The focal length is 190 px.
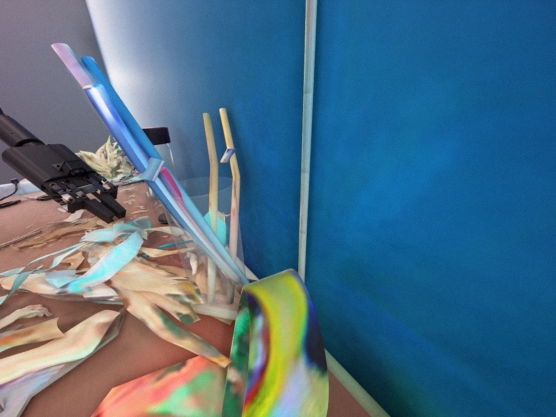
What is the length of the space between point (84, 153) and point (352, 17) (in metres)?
1.181

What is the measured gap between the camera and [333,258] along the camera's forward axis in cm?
14.6

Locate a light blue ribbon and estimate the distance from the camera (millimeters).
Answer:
(107, 264), 207 millimeters

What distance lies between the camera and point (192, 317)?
0.539 ft

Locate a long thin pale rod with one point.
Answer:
(311, 21)

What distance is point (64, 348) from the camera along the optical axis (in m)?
0.159

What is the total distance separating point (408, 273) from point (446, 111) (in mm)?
80

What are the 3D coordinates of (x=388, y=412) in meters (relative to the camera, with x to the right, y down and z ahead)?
(0.083, 0.153, 0.143)

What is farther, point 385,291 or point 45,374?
point 45,374

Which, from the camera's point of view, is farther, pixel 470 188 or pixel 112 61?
pixel 112 61

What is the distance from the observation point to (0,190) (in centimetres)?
65.2

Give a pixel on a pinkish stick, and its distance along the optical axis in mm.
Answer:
[69, 61], 118 mm

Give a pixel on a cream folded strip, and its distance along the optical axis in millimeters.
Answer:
[60, 348], 159 millimeters

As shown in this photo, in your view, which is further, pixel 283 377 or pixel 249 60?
pixel 249 60

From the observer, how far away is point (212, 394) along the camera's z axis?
0.457ft

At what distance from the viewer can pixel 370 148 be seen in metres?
0.103

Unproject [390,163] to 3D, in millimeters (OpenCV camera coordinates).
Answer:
(58, -23, 98)

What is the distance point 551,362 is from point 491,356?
0.058 feet

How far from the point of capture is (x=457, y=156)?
0.254ft

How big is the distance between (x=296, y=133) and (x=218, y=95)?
0.446 ft

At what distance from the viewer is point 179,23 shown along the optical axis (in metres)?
0.251
